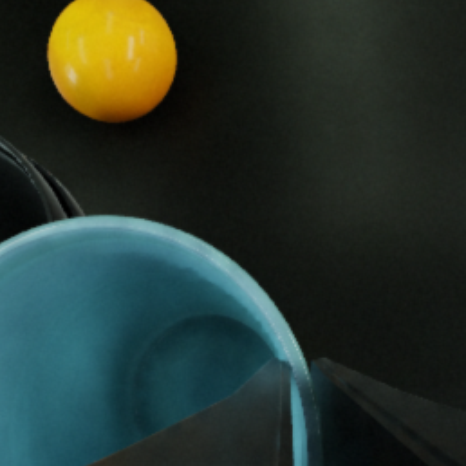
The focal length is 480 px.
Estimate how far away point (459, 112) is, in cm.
29.2
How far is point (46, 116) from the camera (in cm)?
33.3
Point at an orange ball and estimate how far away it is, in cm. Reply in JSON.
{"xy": [121, 67], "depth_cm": 27.3}
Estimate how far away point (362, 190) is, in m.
0.289
